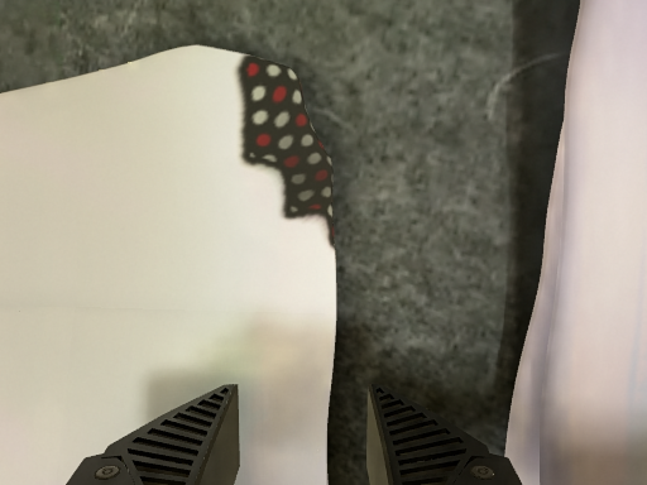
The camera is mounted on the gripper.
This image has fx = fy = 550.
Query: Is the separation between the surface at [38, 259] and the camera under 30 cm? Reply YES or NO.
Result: YES
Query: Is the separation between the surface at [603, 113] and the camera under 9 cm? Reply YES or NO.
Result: NO
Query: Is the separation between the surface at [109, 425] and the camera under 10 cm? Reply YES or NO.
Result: NO
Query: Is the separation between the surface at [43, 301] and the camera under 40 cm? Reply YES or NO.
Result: YES
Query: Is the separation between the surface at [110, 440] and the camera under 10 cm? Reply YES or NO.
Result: NO
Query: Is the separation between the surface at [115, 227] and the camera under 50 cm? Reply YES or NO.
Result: YES
